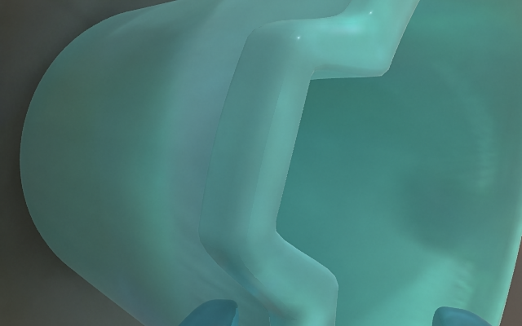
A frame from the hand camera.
Which way is point (170,37) from the gripper, left or right?
a. right
b. left
b. left
How far left or right should I steer the arm to line up with point (127,176)?
a. right: 0.041 m
b. left: 0.041 m
b. left: 0.041 m
how much to nudge the hand left or right for point (43,67)
a. left: 0.085 m
b. right: 0.085 m
a. left: 0.085 m
Please tell me the depth of point (43,67) as seen from the camera.
a. 0.512 m
b. 0.151 m
c. 0.278 m
d. 0.942 m
b. 0.151 m
Tell me whether the jaws would still fall short of point (170,37) once pushed 0.02 m along their axis.
a. Yes
b. No
a. Yes
